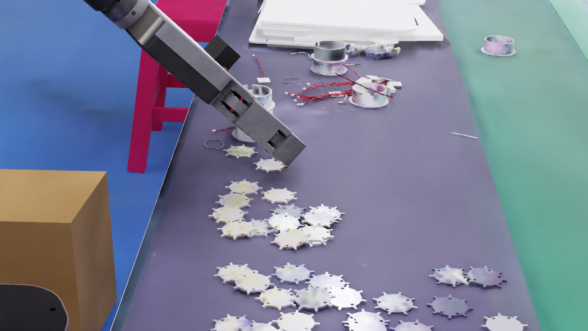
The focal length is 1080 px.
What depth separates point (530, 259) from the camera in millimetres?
1145

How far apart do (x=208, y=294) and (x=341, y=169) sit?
0.343 m

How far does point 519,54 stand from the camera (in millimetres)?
1814

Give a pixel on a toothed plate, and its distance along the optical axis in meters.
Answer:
(269, 165), 1.342 meters

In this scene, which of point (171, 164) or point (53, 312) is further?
point (53, 312)

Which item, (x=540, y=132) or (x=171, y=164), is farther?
(x=540, y=132)

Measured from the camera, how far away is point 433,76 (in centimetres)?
168.7

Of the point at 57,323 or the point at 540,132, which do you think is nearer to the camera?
the point at 540,132

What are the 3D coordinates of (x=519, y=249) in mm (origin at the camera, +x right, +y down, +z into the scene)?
(244, 90, 1166)

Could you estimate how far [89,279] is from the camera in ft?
7.473

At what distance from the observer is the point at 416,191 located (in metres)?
1.290

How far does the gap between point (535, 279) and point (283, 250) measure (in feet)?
0.860

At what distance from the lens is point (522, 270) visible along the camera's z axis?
3.678 feet

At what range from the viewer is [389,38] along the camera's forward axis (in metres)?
1.775

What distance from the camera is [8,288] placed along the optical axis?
2046 mm

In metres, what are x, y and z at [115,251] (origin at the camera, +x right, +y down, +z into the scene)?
(-0.448, 0.215, 2.711)

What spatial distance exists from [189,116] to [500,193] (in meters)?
0.452

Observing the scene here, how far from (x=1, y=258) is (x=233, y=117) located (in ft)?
3.696
